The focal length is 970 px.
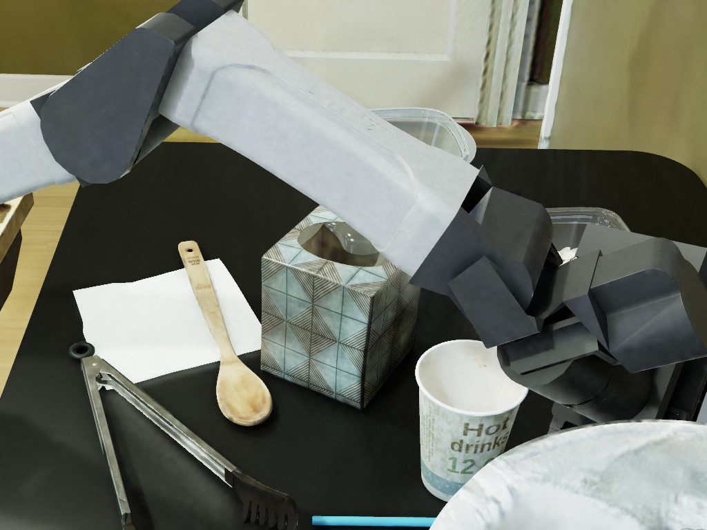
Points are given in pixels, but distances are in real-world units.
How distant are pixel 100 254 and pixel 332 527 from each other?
457mm

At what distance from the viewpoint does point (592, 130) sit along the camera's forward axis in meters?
1.789

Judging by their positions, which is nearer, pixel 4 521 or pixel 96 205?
pixel 4 521

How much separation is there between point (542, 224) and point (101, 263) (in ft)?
2.028

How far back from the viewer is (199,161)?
4.135 ft

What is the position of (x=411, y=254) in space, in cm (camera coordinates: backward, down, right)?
(-55.8, -0.6, 3.4)

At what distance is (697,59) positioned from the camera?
1.313 metres

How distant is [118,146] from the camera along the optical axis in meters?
0.576

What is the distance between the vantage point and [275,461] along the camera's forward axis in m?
0.826

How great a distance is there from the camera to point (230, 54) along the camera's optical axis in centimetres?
54.7

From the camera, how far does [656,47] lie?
1.468 m

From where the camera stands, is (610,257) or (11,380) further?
(11,380)

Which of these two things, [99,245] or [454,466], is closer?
[454,466]

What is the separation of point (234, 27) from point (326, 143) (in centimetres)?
9.1

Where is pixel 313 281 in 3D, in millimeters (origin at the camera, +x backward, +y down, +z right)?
(-830, 14, -35)

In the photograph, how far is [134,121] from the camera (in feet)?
1.845

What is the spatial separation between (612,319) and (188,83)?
0.275 m

